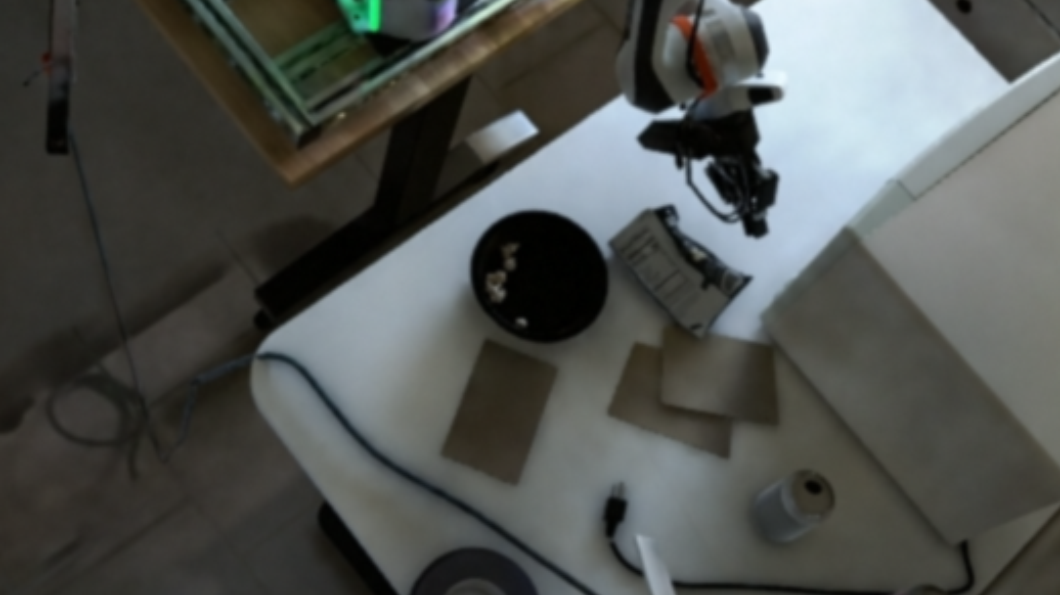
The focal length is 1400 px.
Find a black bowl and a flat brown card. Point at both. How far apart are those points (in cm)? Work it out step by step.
Black bowl: at (553, 260), depth ≈ 186.1 cm
Flat brown card: at (704, 377), depth ≈ 182.5 cm
Offset in the image plane ≈ 24.6 cm
Depth offset = 186.1 - 182.5 = 3.6 cm
Distance = √(offset in the image plane² + depth offset²) = √(24.6² + 3.6²) = 24.9 cm
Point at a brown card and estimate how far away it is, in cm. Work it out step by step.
Position in the image: (506, 381)
Edges: (478, 470), (522, 354)
Apparent span = √((522 - 478)² + (470 - 354)²) = 124 px
Real span ≈ 16.1 cm
Distance = focal length · real span / apparent span = 1400 · 16.1 / 124 = 181.8 cm
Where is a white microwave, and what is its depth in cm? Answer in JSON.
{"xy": [999, 270], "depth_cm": 162.2}
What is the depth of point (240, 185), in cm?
264.9
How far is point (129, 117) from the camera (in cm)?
267.0
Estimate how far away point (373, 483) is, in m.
1.70
